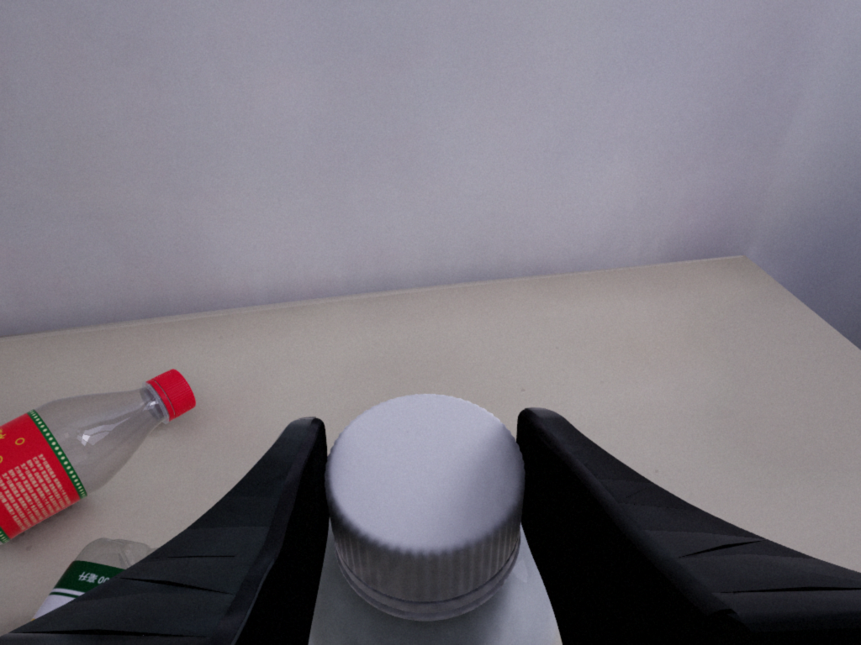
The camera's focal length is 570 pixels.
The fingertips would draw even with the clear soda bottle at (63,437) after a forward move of 18.2 cm.
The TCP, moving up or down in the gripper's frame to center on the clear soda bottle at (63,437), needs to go 10.6 cm down.
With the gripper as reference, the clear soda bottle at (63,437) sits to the left.
